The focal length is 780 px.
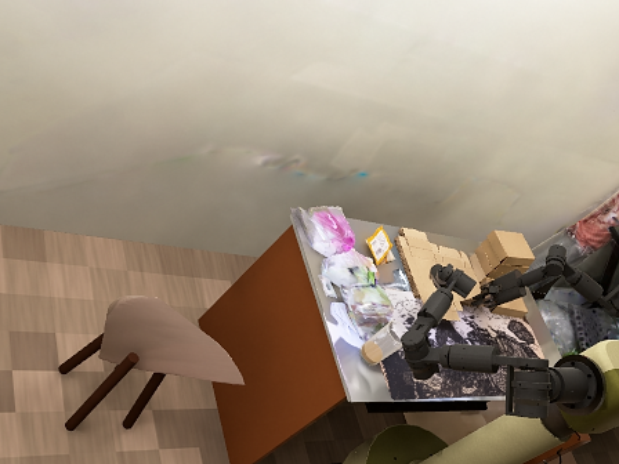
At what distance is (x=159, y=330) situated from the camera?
7.432 ft

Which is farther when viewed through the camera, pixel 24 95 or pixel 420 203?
pixel 420 203

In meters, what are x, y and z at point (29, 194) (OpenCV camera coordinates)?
(-0.969, -0.132, 2.691)

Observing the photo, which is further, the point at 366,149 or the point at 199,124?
the point at 366,149

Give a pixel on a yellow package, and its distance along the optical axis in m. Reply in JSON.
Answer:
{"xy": [375, 242], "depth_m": 2.719}

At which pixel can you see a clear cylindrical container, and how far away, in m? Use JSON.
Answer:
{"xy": [383, 339], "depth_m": 2.322}

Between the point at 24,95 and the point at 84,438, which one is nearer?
the point at 24,95

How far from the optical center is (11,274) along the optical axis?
2699 mm

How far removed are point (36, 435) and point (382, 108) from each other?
160.7 centimetres

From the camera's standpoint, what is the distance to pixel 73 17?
212.2 cm

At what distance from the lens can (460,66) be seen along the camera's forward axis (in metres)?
2.753

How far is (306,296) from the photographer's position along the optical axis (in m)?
2.550

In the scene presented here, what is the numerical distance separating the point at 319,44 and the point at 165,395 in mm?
1338

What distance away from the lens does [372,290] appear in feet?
8.190

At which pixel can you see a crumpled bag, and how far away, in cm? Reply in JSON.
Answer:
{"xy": [361, 307], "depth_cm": 247.7}

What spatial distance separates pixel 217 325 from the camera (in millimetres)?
2948

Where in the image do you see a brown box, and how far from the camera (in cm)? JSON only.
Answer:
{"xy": [513, 243], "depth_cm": 303.7}

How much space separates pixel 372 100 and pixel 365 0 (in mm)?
473

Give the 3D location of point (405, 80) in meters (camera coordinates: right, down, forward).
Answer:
(0.337, -0.531, 2.733)

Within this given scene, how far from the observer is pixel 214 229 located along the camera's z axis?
319.9 cm

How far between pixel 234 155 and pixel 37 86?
762 mm

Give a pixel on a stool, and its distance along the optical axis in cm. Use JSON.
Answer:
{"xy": [123, 337], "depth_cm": 232.4}
